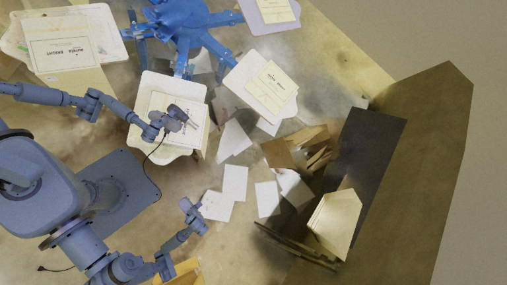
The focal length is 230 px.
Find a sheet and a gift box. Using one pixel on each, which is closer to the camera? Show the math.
Sheet: pixel (299, 193), depth ~ 260.2 cm
Gift box: pixel (262, 85), depth ~ 164.5 cm
Comparison: 164.5 < 260.2
Closer to the camera: gift box
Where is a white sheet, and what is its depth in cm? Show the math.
Location: (268, 194)
Opposite edges: (265, 182), (270, 216)
Span in pixels = sqrt((270 - 265)**2 + (216 - 182)**2) = 34 px
Actual span ~ 34.9 cm
Depth = focal length * actual span / span in pixels = 230 * 34.9 / 34 = 236.1 cm
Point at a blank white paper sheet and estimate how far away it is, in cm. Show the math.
Location: (236, 175)
Opposite edges: (233, 197), (236, 165)
Span in pixels = sqrt((236 - 233)**2 + (197 - 165)**2) = 32 px
Actual span ~ 32.7 cm
Depth = focal length * actual span / span in pixels = 230 * 32.7 / 32 = 235.0 cm
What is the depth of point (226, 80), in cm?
156.9
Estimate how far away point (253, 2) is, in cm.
180.0
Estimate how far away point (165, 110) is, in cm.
137.5
